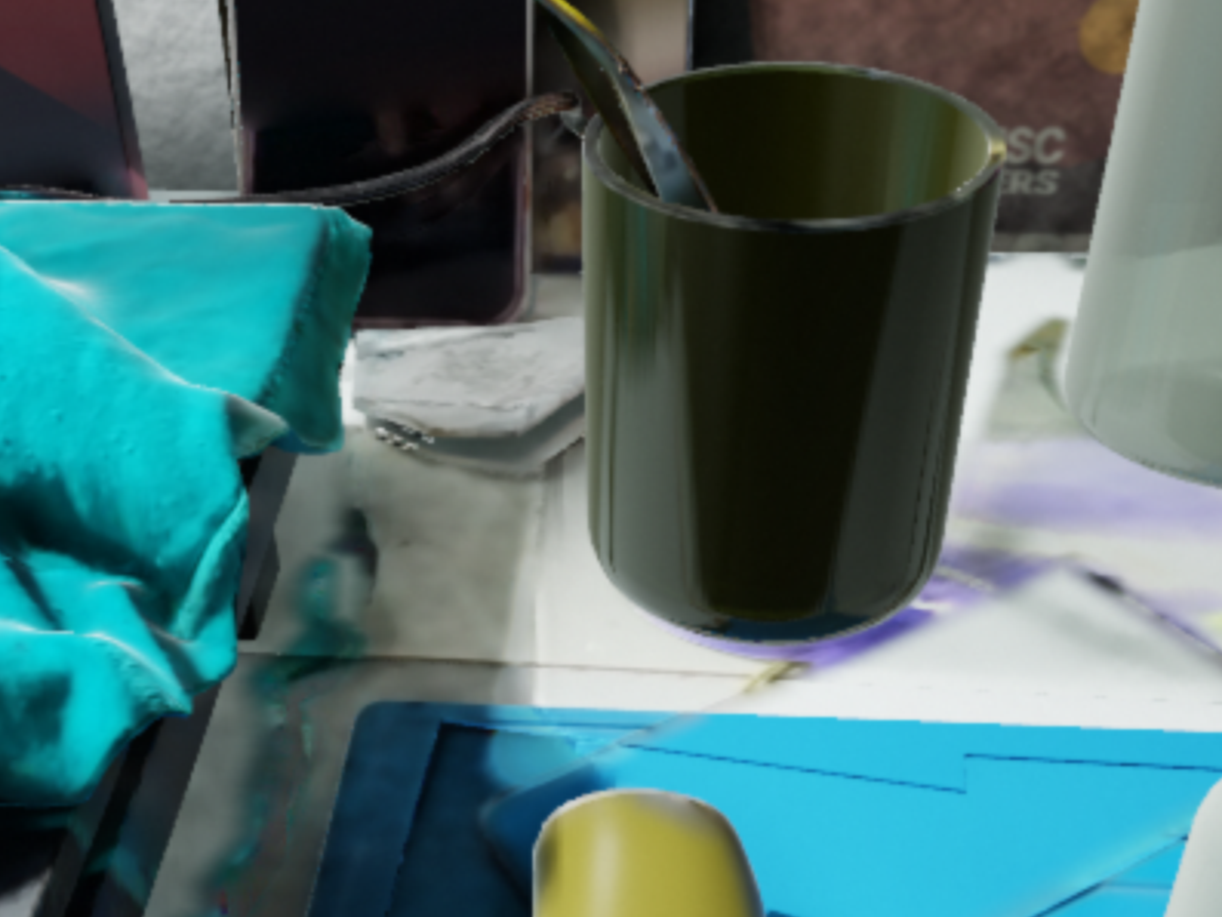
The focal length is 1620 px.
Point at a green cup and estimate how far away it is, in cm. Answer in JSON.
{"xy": [807, 284], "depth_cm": 29.3}
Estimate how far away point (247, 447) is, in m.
0.260
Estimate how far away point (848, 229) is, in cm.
28.7
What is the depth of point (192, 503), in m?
0.252
